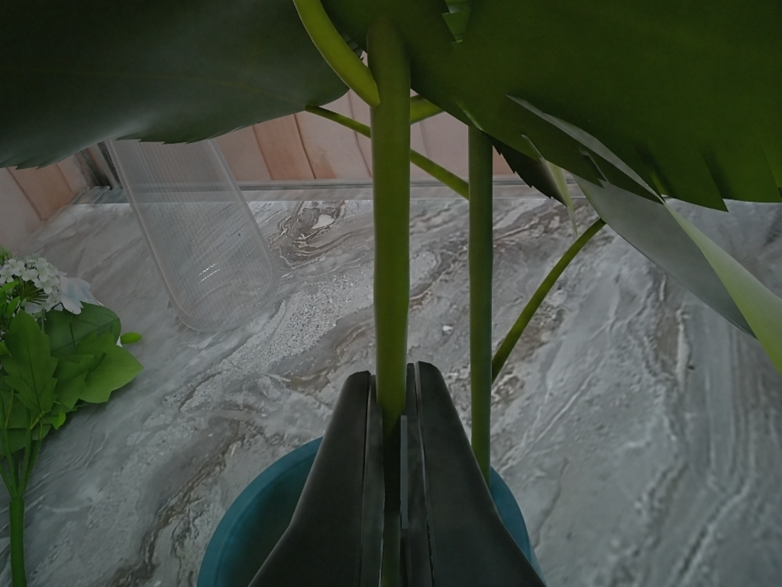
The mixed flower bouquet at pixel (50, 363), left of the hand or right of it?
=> left
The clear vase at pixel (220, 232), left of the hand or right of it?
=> left
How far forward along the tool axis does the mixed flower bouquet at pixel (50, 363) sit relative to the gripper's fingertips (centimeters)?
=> 24.3
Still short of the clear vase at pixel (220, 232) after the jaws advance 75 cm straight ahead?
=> no
